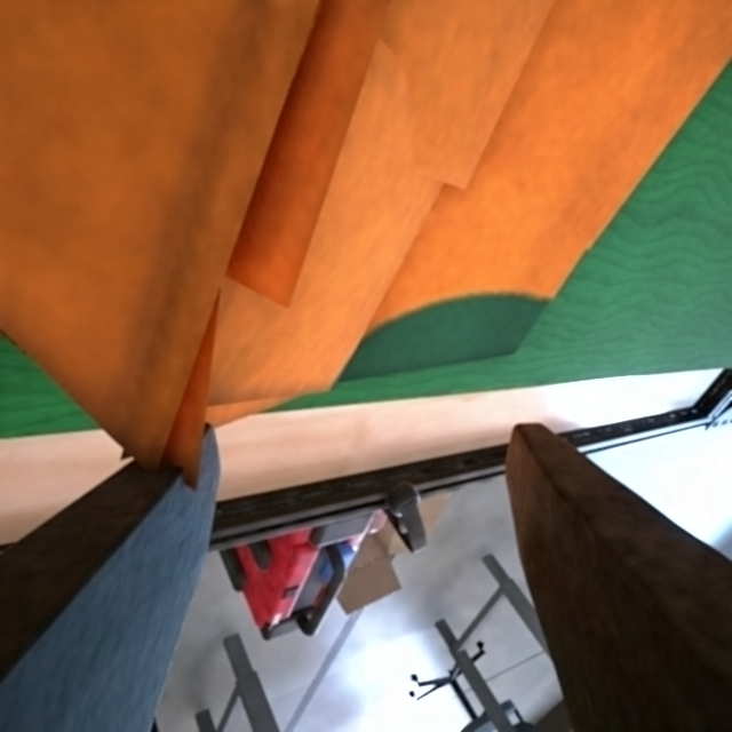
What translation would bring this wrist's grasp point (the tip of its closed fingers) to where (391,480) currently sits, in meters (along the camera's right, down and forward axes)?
(0.018, 0.067, 0.323)

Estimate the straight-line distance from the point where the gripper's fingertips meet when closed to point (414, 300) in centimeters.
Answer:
8.1

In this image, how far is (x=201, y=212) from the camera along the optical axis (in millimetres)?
66

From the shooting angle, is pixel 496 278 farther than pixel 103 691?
Yes

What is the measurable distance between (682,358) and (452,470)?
0.170 meters

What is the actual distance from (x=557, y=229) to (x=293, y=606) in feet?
4.868

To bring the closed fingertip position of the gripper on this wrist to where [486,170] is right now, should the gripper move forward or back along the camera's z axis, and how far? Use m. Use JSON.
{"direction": "forward", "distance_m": 0.061}

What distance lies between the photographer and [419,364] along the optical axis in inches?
7.38

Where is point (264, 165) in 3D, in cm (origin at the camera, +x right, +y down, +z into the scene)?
(-1.2, -2.3, 7.0)

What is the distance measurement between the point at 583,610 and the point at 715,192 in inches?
8.92

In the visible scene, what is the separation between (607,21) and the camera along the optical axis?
0.470 feet

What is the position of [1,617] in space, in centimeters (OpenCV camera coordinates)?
(-3.0, 2.1, 5.0)

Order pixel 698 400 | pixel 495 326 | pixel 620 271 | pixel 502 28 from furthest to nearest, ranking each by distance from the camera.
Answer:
1. pixel 698 400
2. pixel 620 271
3. pixel 495 326
4. pixel 502 28

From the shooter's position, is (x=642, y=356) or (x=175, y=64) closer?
(x=175, y=64)

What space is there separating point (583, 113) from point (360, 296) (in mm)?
81

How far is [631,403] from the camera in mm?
561

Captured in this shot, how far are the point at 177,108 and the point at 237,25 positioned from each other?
1.0cm

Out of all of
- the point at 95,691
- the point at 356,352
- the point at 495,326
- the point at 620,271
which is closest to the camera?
the point at 95,691

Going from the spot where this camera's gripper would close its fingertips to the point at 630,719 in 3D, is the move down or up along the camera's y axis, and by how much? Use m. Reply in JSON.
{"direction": "down", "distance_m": 0.023}

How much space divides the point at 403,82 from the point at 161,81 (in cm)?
4.2

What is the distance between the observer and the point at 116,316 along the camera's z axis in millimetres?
70

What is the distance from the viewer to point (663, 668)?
2.03 inches

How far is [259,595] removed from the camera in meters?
1.495

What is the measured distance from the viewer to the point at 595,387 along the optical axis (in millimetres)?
498

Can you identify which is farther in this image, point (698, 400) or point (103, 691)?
point (698, 400)

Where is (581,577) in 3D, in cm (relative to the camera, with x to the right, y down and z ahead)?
(2.3, 2.3, 6.6)

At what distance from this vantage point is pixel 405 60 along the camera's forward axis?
0.300ft
